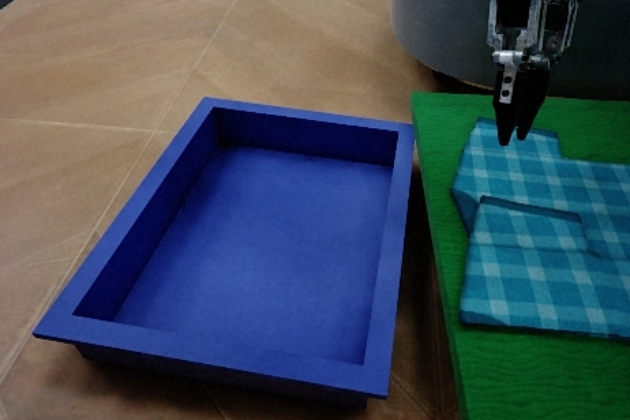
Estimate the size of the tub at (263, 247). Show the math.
Physical span ≈ 29.6 cm
Edge pixels: (107, 229), (400, 268)
Apparent span = √((400 - 107)² + (268 - 229)²) = 296 px
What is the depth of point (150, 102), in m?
0.751
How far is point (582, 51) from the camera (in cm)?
63.0
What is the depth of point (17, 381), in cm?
42.5
